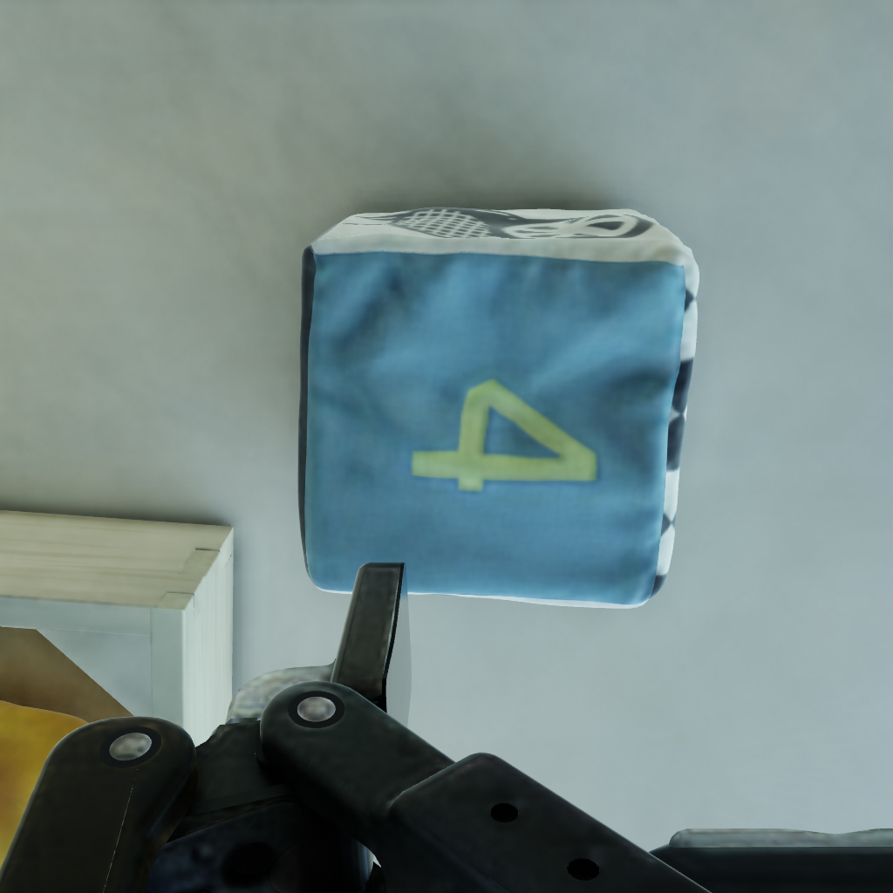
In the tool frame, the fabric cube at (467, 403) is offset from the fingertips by 36 mm left, 15 mm up and 52 mm forward.
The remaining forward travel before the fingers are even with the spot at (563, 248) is 53 mm.
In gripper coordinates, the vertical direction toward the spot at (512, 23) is up.
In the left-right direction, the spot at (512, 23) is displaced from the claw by 25 mm left.
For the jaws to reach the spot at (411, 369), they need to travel 47 mm left, 23 mm up and 51 mm forward.
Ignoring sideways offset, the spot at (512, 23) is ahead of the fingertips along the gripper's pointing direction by 136 mm.
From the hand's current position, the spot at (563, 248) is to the left.
